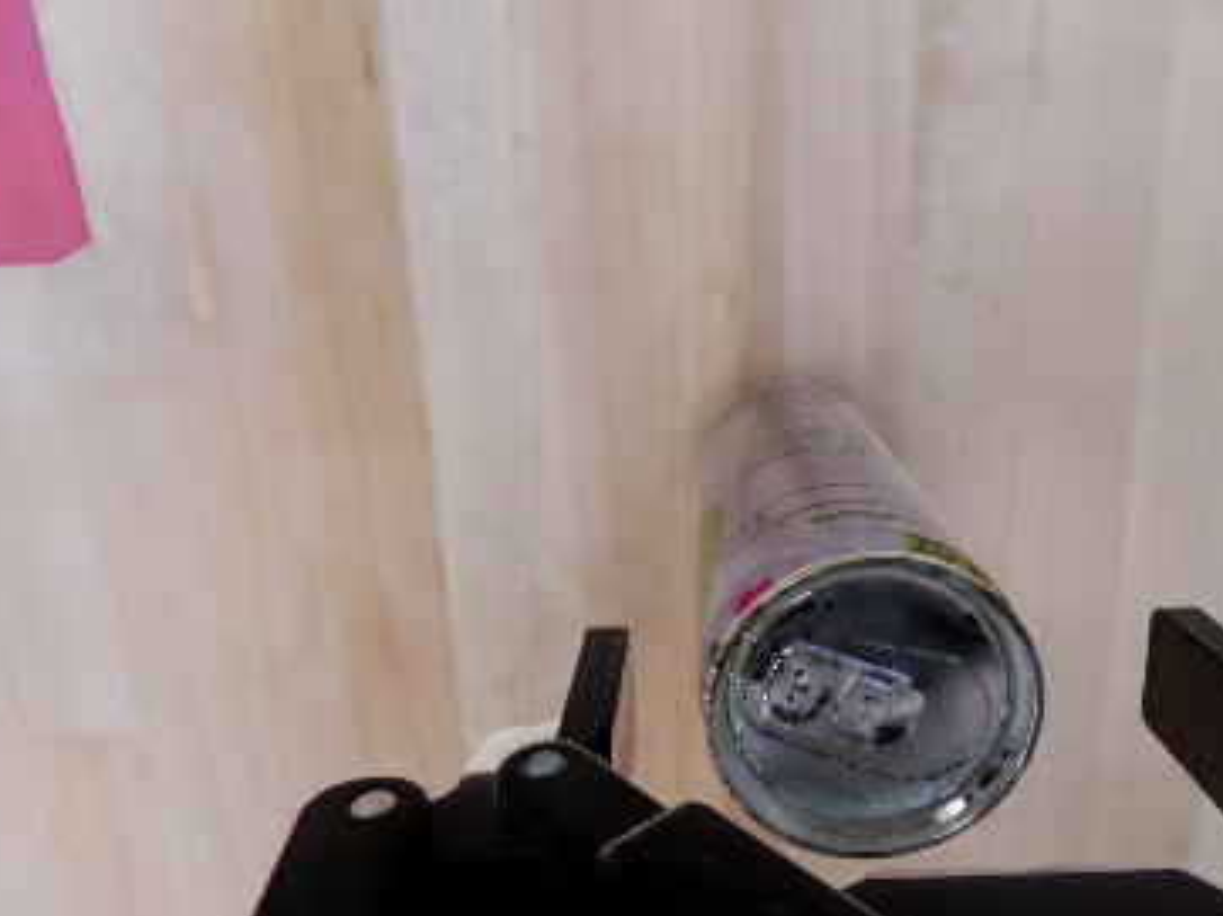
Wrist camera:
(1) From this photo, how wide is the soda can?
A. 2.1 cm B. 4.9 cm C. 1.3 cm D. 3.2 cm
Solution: B. 4.9 cm
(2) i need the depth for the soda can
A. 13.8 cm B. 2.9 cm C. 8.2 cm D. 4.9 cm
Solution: A. 13.8 cm
